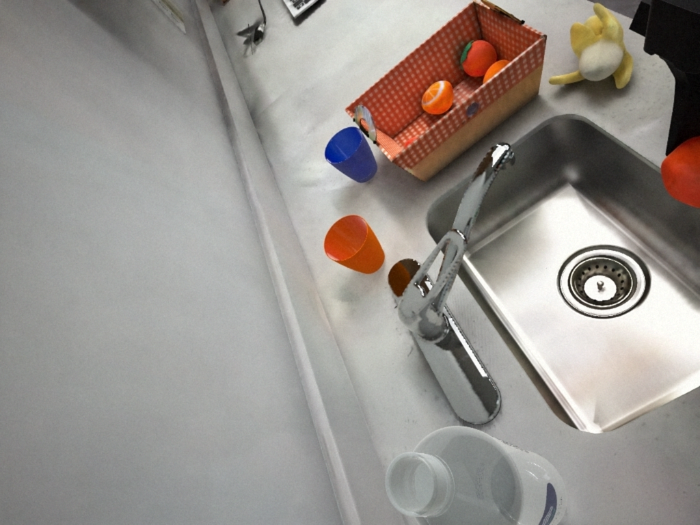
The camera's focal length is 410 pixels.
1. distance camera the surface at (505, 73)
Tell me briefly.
Roughly 56.1 cm from the viewpoint.
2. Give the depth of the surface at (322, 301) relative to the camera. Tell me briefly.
68.3 cm or so.
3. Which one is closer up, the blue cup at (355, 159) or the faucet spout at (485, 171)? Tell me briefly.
Should be the faucet spout.
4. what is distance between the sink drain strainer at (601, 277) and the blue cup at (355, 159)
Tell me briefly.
Close to 43.3 cm.
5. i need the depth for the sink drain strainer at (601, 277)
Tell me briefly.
63.8 cm, roughly.
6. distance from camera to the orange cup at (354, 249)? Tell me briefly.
66.8 cm.
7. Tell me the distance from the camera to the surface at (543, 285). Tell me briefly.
Roughly 65.0 cm from the viewpoint.
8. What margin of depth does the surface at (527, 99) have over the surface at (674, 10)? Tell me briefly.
That's about 41.1 cm.
